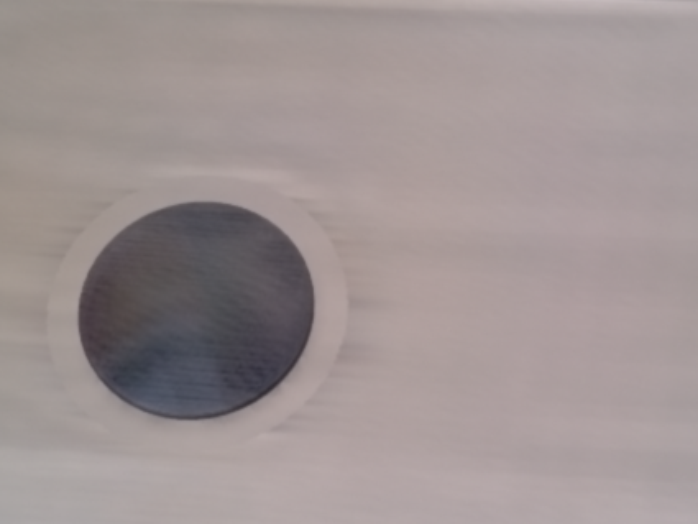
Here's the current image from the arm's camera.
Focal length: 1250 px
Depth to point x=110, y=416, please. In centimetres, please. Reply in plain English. Point x=110, y=416 lies at roughly 24.0 centimetres from the camera.
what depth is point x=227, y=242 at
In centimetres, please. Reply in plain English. Point x=227, y=242 sits 25.3 centimetres from the camera.
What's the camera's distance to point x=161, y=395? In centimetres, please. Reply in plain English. Point x=161, y=395 lies at roughly 24.0 centimetres from the camera.
